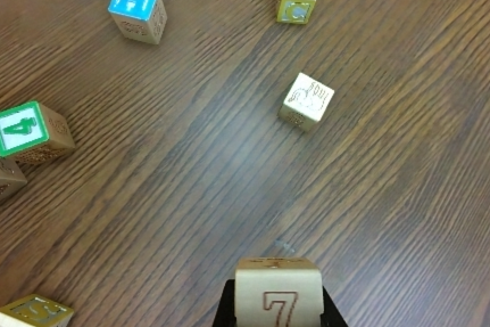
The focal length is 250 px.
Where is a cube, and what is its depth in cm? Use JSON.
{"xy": [138, 17], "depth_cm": 18.9}
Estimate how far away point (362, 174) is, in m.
0.214
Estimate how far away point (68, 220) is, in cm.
18.0
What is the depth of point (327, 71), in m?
0.233
